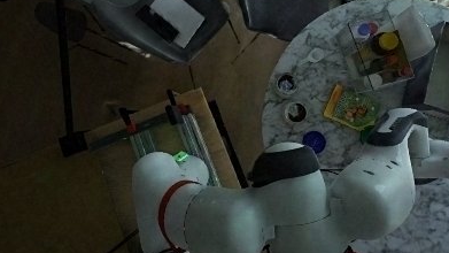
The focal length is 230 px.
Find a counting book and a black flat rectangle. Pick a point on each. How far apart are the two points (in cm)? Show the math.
Counting book: at (349, 107), depth ≈ 88.8 cm
Black flat rectangle: at (157, 21), depth ≈ 121.9 cm
Offset across the image ≈ 95.0 cm
Depth offset = 121.9 − 88.8 = 33.1 cm
Straight-line distance = √(offset across the image² + depth offset²) = √(95.0² + 33.1²) = 100.6 cm
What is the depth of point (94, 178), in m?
0.919
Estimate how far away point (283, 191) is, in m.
0.340
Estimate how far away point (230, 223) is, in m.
0.322
